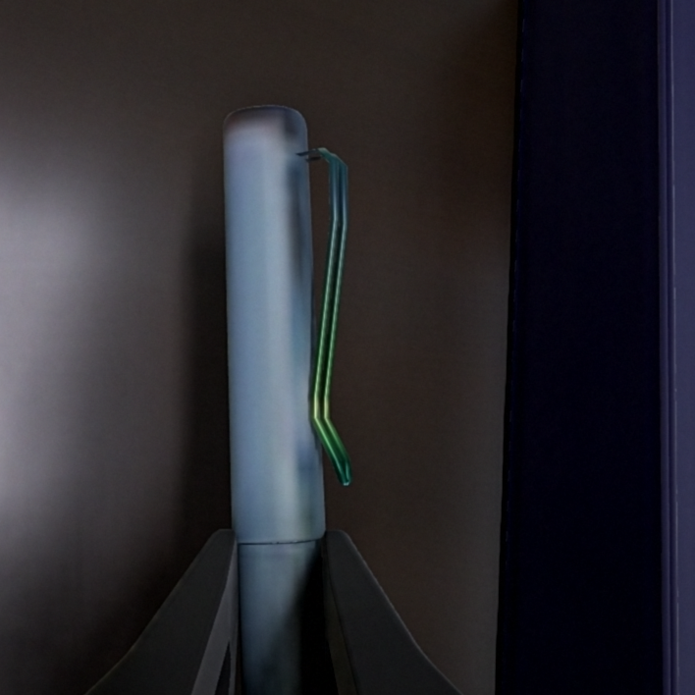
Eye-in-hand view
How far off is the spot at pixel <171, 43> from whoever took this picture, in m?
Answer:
Approx. 0.164m.
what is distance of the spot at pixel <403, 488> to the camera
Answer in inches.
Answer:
Approx. 6.9in.
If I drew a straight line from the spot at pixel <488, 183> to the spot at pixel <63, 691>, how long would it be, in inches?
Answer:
Approx. 6.1in.
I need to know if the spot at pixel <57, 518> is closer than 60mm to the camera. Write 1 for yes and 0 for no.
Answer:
0
